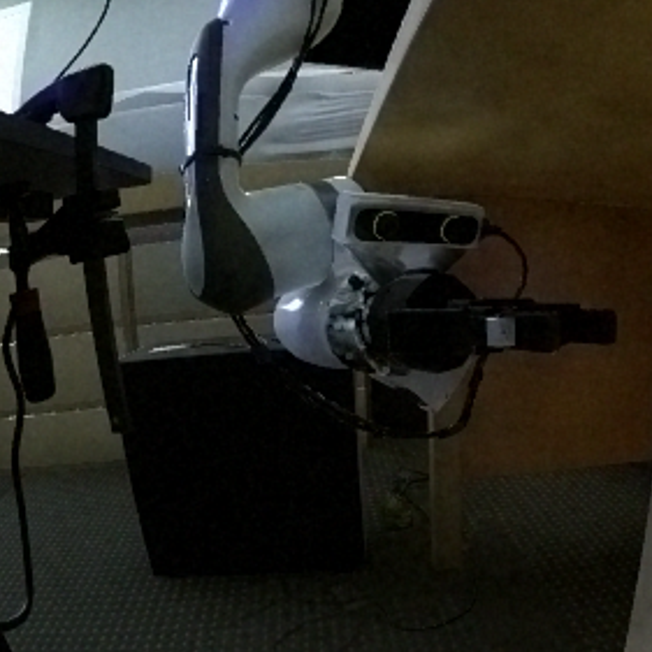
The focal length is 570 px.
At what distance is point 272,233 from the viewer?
0.46 m

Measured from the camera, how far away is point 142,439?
106.6 centimetres

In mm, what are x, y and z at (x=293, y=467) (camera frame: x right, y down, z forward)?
(-65, 261, 1051)

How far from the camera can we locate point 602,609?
2.790ft

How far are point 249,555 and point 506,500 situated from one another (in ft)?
2.26

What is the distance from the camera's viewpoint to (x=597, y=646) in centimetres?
75.2

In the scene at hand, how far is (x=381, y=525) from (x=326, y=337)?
94.2 centimetres

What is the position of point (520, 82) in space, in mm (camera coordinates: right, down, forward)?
(98, -140, 288)

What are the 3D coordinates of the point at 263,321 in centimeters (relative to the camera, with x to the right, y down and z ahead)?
(-19.4, -1.8, 177.0)

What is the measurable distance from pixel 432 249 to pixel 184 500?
2.697 feet

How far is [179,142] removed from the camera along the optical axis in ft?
5.68

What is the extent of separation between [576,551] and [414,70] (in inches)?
43.80

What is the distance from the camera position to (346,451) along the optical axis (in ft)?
3.41

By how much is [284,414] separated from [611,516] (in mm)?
838

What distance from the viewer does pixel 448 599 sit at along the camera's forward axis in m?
0.96

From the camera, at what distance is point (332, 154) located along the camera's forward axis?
1.73 m

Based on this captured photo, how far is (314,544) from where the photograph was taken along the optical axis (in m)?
1.07

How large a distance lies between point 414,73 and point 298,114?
152.2 cm
